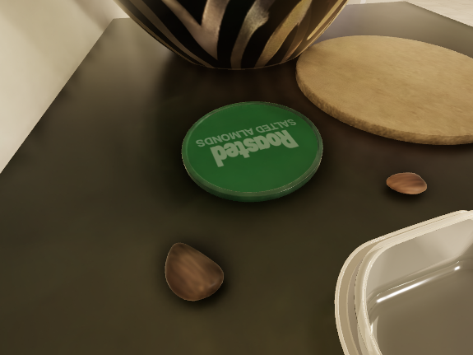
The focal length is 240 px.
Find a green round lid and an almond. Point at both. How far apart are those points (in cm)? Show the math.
Green round lid: pixel (234, 161), depth ≈ 14.1 cm
Almond: pixel (181, 272), depth ≈ 9.2 cm
Offset across the image ≈ 4.3 cm
Depth offset = 14.1 - 9.2 = 4.9 cm
Total distance = sqrt(offset across the image^2 + depth offset^2) = sqrt(4.3^2 + 4.9^2) = 6.5 cm
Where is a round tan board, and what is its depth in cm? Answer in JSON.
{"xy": [387, 106], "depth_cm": 17.6}
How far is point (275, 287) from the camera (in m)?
0.097
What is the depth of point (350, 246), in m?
0.110
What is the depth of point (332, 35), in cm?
30.7
